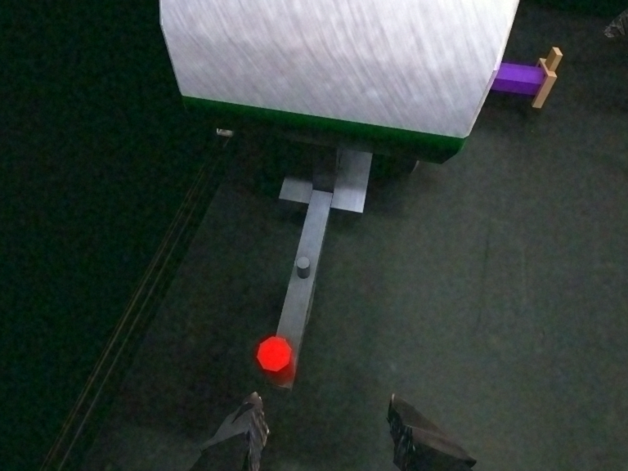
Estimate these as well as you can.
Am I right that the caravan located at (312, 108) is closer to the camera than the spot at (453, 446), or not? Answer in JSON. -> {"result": false}
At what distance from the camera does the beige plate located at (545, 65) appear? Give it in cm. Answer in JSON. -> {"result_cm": 43.5}
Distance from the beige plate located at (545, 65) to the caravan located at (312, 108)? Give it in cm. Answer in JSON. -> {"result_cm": 37.1}
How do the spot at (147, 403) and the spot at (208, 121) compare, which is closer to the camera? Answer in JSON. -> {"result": "spot at (208, 121)"}
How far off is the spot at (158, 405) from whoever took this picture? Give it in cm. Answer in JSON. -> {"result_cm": 31.8}
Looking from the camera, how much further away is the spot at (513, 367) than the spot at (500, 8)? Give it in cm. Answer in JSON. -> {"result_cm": 17.3}
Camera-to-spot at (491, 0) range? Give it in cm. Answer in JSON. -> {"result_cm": 16.3}
